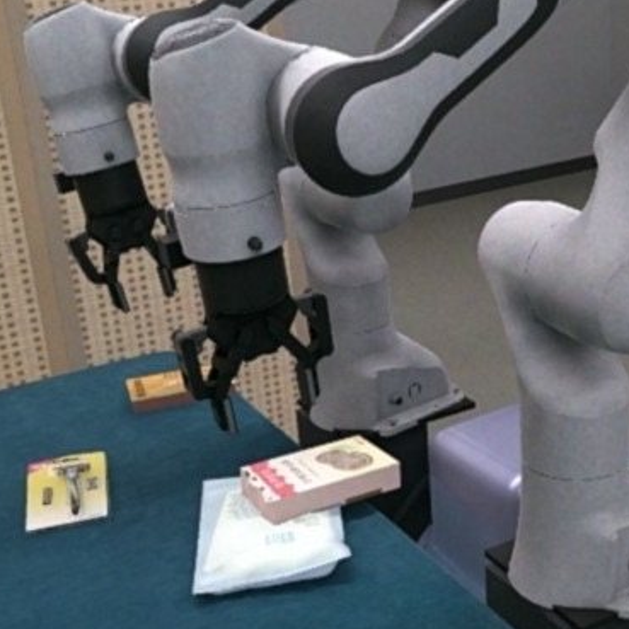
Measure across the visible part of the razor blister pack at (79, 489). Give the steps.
Real size ≈ 9.9 cm
Opposite edges: (27, 499), (108, 484)
Apparent size = sqrt((108 - 27)^2 + (499 - 484)^2) = 82 px
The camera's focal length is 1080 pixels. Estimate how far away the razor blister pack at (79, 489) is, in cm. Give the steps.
Depth = focal length * real size / apparent size = 1080 * 9.9 / 82 = 130.4 cm
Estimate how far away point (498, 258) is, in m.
1.040
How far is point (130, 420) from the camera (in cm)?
156.9
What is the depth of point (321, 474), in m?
1.268
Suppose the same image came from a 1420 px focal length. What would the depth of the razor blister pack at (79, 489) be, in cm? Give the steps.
Depth = focal length * real size / apparent size = 1420 * 9.9 / 82 = 171.4 cm
